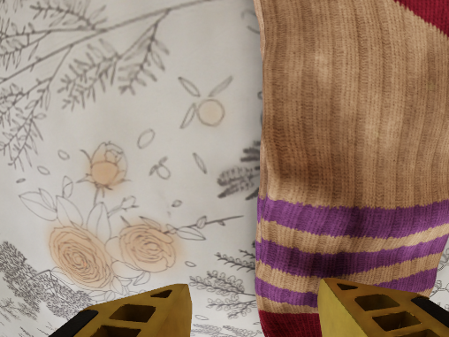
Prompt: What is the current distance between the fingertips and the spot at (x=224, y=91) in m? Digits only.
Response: 0.072

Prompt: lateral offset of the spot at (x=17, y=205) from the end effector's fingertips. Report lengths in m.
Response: left by 0.120

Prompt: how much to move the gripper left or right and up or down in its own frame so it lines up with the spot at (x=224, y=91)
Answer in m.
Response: left by 0.010 / up by 0.068

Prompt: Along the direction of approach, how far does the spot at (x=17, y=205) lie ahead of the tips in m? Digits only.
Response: 0.022

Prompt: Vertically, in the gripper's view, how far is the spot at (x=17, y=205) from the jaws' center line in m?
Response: up by 0.022

